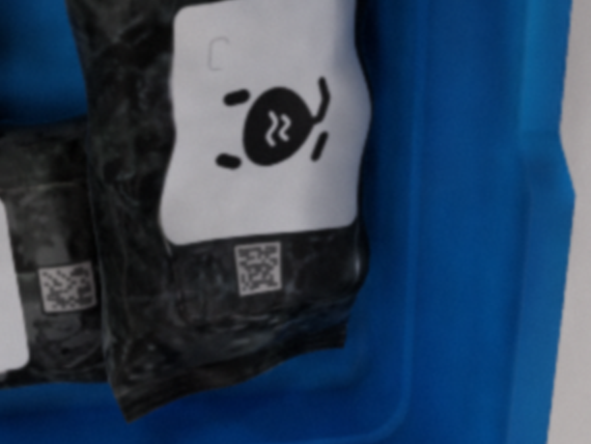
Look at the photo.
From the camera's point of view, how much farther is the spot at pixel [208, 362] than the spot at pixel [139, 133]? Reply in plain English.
Around 36 mm, I think.
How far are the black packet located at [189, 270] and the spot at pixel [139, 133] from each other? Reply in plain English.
It's about 40 mm.
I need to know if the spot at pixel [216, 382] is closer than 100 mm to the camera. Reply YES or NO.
NO.
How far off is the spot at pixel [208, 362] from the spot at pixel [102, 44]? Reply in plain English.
I get 95 mm.
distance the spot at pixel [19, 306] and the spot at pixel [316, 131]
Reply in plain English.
Around 92 mm, point to point.
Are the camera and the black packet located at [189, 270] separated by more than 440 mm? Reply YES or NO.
NO.
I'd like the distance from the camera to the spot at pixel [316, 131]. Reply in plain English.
Approximately 239 mm.
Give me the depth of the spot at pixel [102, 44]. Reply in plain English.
Approximately 207 mm.
